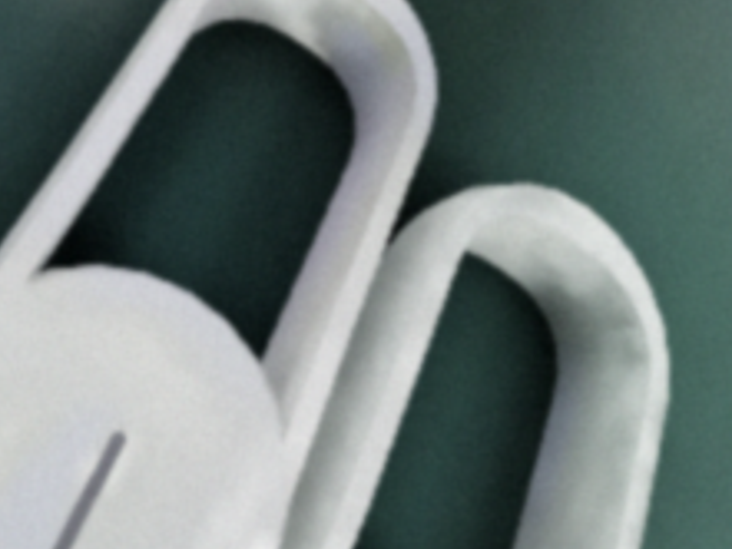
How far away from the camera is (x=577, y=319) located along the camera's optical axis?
17.9 centimetres

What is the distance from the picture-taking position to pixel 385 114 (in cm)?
16.0

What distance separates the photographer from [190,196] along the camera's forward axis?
0.482 ft

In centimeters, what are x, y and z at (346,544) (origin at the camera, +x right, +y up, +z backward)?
(-0.5, -4.1, -11.9)

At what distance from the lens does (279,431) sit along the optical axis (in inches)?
4.65

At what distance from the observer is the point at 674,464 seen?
0.198 metres

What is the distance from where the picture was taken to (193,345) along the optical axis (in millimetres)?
113

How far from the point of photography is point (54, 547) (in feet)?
0.312

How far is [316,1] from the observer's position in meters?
0.156

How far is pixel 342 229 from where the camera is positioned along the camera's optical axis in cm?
14.5
